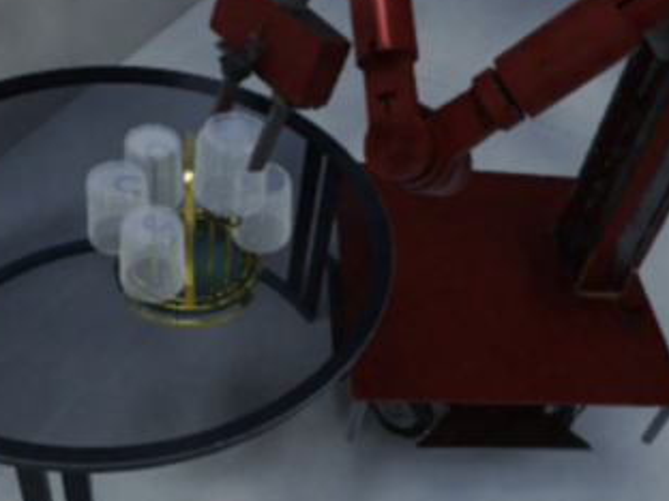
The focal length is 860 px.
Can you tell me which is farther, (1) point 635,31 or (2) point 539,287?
(2) point 539,287

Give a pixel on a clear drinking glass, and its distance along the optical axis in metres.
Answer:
[146, 251], 1.004 metres

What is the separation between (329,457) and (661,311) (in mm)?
859

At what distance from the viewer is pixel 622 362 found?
1426 mm

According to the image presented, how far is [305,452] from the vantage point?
1.53 metres

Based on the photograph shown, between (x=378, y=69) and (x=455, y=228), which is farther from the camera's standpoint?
(x=455, y=228)

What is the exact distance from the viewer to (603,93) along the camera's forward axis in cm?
251.0

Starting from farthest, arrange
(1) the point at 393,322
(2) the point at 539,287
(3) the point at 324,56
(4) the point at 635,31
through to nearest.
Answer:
(2) the point at 539,287 → (1) the point at 393,322 → (3) the point at 324,56 → (4) the point at 635,31

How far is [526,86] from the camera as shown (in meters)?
0.75

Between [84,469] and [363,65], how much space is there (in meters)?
0.56

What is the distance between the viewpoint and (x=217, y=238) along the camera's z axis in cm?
124.8

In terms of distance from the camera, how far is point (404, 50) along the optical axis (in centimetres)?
78.1

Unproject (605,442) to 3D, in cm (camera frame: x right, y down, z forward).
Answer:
(52.0, 36.8, 163.1)

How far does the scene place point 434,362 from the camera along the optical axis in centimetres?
137.4

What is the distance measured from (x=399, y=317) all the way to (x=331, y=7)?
147.9 centimetres

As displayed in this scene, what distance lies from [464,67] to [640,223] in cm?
119.5

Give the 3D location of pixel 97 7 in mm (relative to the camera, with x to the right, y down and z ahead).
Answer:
(-561, -578, 2078)

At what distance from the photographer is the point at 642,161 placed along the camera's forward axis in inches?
50.38
